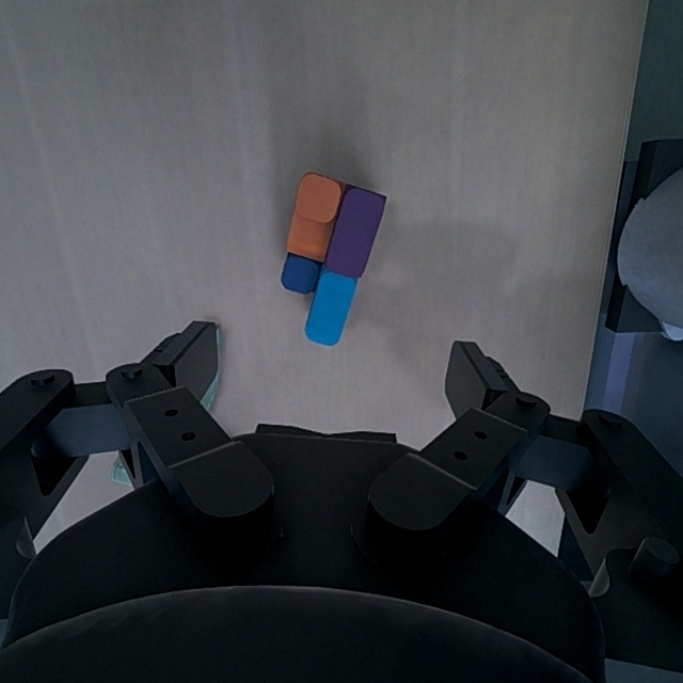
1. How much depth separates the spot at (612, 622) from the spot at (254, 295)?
34.0 centimetres
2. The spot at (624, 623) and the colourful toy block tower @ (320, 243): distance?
28.5 centimetres
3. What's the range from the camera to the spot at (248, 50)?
33.2 centimetres
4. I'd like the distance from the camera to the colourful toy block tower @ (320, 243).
31.4 centimetres
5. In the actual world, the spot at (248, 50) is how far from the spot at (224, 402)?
32.8 centimetres
